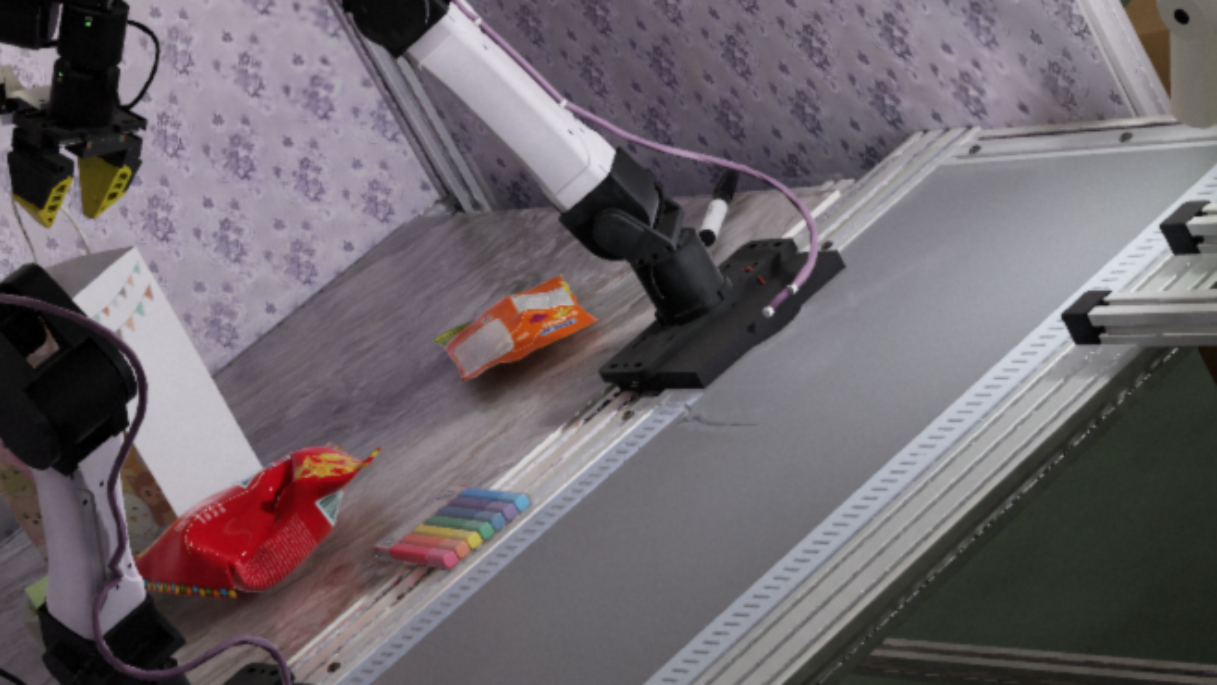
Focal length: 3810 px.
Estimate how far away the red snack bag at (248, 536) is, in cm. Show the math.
True span ≈ 19.8 cm
Endpoints: (153, 590), (353, 479)
Span in the image = √((353 - 153)² + (590 - 479)²) = 229 px
Depth = focal length · true span / span in the image = 3810 · 19.8 / 229 = 329.4 cm
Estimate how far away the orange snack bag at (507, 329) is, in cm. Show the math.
True span ≈ 12.5 cm
Endpoints: (451, 357), (574, 297)
Span in the image = √((574 - 451)² + (357 - 297)²) = 137 px
Depth = focal length · true span / span in the image = 3810 · 12.5 / 137 = 347.6 cm
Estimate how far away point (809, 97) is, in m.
3.516
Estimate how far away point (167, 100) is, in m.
3.884
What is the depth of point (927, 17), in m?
3.318
